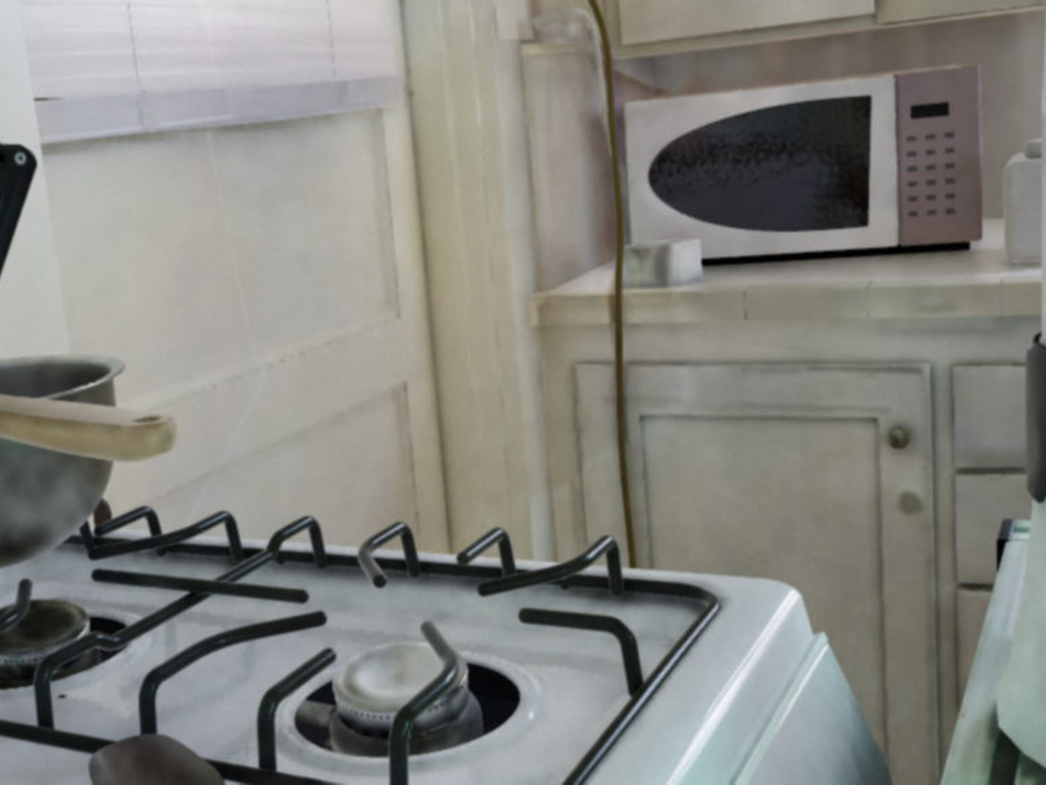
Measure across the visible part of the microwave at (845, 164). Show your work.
Real size: about 48.4 cm
Opposite edges: (627, 178), (981, 156)
Apparent size = sqrt((981 - 627)^2 + (178 - 156)^2) = 355 px
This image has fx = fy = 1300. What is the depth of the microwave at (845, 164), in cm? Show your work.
Depth = focal length * real size / apparent size = 1300 * 48.4 / 355 = 177.2 cm
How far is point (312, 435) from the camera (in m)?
1.62
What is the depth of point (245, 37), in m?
1.44
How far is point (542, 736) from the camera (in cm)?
54.3
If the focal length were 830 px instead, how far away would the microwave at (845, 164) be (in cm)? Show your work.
Depth = focal length * real size / apparent size = 830 * 48.4 / 355 = 113.2 cm
